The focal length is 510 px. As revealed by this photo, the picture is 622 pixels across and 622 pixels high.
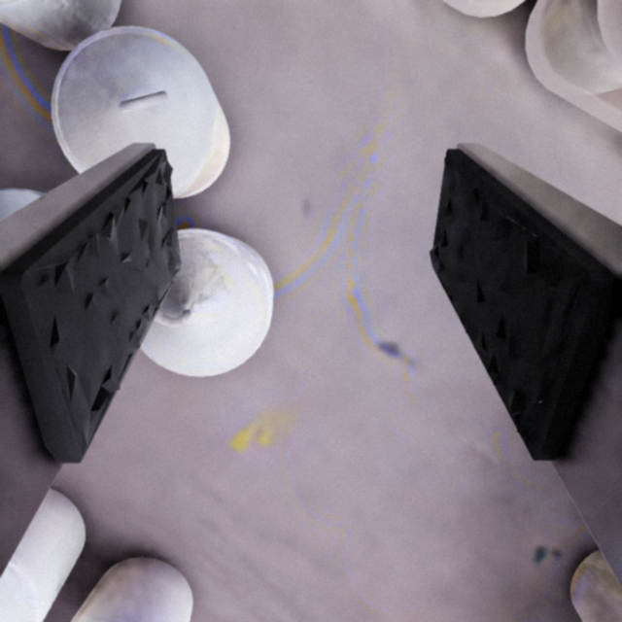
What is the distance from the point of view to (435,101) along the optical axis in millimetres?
152

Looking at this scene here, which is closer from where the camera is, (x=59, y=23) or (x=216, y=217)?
(x=59, y=23)

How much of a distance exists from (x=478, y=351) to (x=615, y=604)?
13.9cm

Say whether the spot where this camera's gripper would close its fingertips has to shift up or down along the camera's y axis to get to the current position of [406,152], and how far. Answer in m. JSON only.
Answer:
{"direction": "up", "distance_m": 0.030}

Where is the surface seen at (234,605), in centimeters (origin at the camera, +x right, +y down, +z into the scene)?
(-2.8, 10.6, 18.4)

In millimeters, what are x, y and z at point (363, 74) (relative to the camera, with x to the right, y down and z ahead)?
(16, -70, 151)

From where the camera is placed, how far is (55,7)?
120 millimetres

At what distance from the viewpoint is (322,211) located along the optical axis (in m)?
0.158

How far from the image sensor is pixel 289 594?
18.3cm

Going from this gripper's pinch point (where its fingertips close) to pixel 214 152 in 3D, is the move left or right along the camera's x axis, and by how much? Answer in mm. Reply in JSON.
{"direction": "left", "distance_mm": 23}

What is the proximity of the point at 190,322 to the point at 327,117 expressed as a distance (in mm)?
77

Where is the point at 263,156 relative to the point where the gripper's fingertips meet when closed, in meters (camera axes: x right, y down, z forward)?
(-0.014, -0.029, 0.062)

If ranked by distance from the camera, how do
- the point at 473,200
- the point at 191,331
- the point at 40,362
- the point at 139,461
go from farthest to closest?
the point at 139,461
the point at 191,331
the point at 473,200
the point at 40,362

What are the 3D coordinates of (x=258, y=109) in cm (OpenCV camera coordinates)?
(-1.6, -6.0, 15.2)

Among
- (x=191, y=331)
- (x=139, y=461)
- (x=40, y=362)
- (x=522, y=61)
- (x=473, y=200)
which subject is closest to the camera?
(x=40, y=362)

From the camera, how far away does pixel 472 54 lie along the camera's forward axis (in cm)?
15.0

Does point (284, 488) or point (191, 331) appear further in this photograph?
point (284, 488)

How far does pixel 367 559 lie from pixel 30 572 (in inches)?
4.20

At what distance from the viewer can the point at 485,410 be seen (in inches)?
6.71

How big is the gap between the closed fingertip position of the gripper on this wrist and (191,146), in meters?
0.041

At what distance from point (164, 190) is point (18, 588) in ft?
0.398

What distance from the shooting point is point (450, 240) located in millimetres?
84

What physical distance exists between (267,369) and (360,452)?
0.140ft

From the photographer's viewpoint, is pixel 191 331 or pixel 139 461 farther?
pixel 139 461

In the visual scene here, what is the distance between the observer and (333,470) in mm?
174

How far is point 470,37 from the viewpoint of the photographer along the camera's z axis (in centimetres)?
14.9
